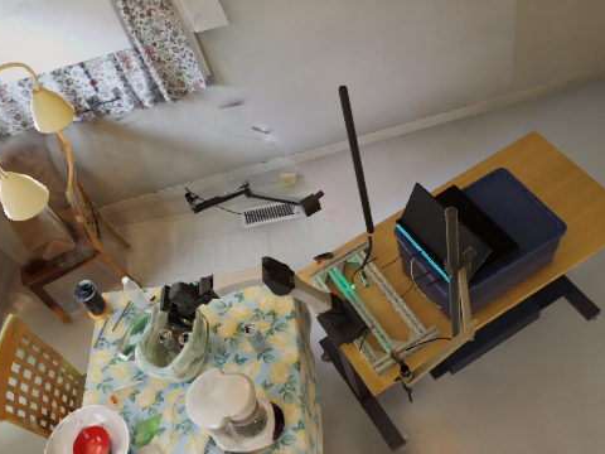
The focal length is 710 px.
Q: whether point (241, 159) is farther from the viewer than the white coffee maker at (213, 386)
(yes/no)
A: yes
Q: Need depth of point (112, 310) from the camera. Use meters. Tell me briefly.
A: Maybe 3.00 m.
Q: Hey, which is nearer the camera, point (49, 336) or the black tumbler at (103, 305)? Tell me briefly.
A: the black tumbler at (103, 305)
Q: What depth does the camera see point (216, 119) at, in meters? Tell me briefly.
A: I'd say 3.91 m.
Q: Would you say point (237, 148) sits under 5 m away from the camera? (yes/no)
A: yes
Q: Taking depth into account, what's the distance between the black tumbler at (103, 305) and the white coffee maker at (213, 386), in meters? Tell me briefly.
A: My estimate is 0.83 m.
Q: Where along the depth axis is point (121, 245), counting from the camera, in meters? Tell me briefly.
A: Point (121, 245) sits about 4.18 m away.
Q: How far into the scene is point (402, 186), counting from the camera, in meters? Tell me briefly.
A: Depth: 4.04 m.
